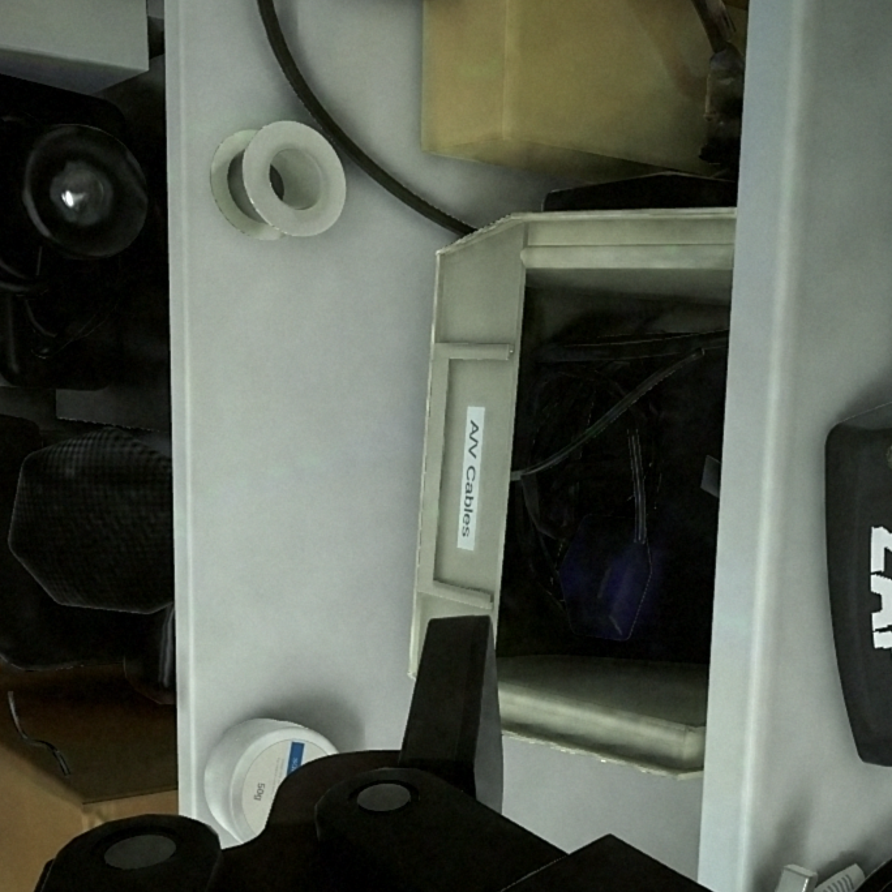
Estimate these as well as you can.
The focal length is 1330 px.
Is the target, the spot at pixel (254, 267), left or right of where the fingers are?
left

Would the gripper still be short of the spot at pixel (254, 267) after advancing 30 centimetres in the direction it points? Yes or no?
Yes

Looking down the gripper's axis, how far ahead of the tips is the spot at pixel (734, 693)? Report lengths in cm.
12.9

Determine whether the spot at pixel (771, 286) is within 30 centimetres of the end-effector fingertips. Yes or no?
Yes

